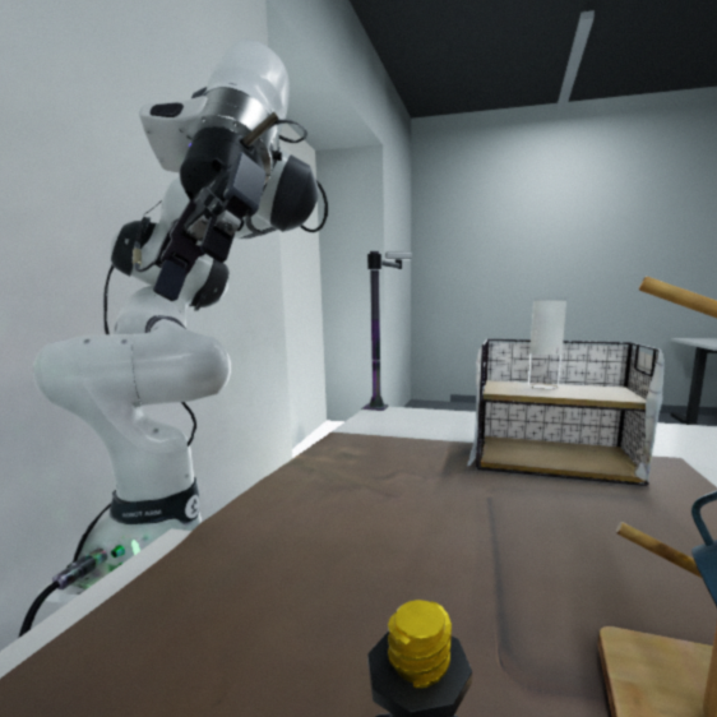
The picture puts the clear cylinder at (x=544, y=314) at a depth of 788 mm.
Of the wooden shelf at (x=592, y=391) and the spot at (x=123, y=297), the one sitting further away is the spot at (x=123, y=297).
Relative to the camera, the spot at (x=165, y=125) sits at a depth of 477 mm.
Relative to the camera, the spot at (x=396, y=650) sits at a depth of 120 mm.
